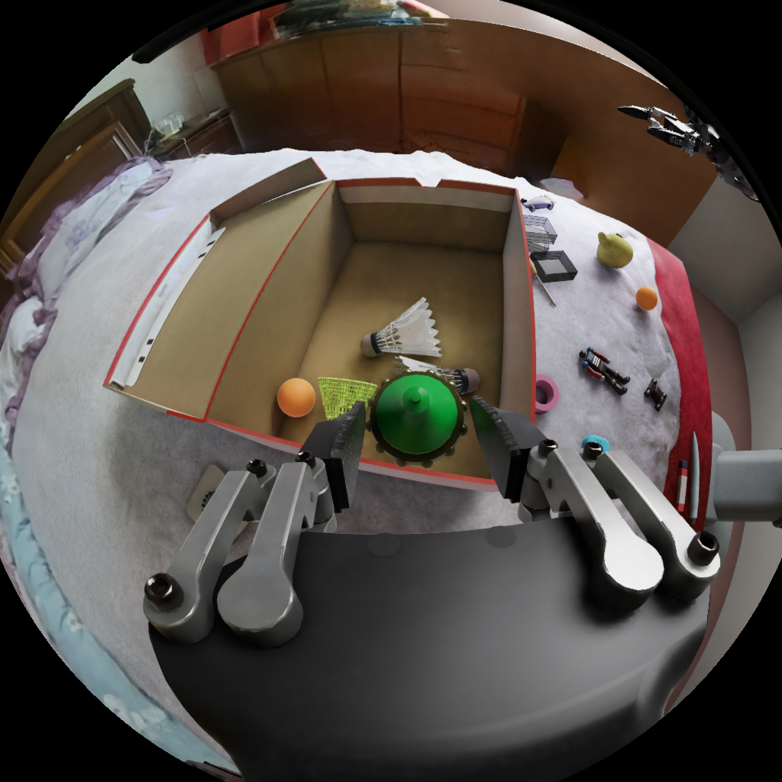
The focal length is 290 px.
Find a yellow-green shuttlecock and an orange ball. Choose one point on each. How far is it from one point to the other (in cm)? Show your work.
Yellow-green shuttlecock: pixel (373, 389), depth ≈ 27.0 cm
Orange ball: pixel (292, 396), depth ≈ 27.1 cm
Offset across the image ≈ 7.8 cm
Depth offset = 27.1 - 27.0 = 0.1 cm
Total distance = √(offset across the image² + depth offset²) = √(7.8² + 0.1²) = 7.8 cm
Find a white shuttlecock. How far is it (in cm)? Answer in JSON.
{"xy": [421, 337], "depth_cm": 26.9}
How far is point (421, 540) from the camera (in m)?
0.05
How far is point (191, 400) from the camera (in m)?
0.21
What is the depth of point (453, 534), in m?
0.05
